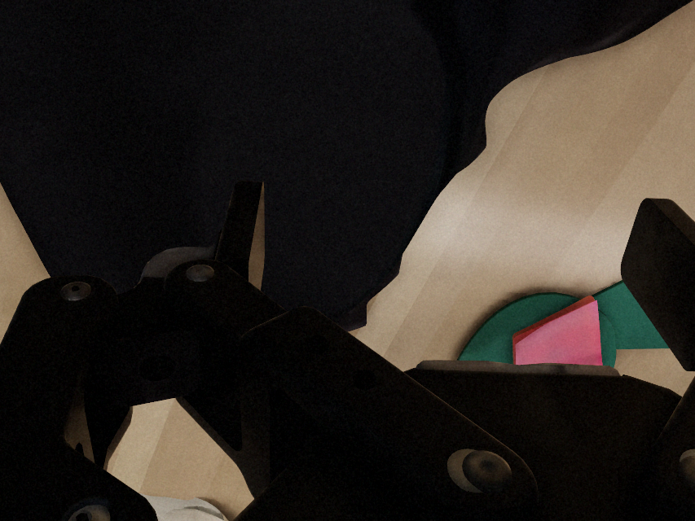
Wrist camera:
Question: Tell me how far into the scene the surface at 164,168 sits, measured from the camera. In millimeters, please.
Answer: about 289 mm

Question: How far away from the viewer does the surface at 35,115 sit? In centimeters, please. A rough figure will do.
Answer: about 38 cm

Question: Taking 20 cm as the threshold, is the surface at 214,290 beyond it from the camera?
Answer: no

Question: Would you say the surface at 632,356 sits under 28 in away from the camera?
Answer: yes

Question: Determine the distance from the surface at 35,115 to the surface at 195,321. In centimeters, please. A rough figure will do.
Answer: about 33 cm

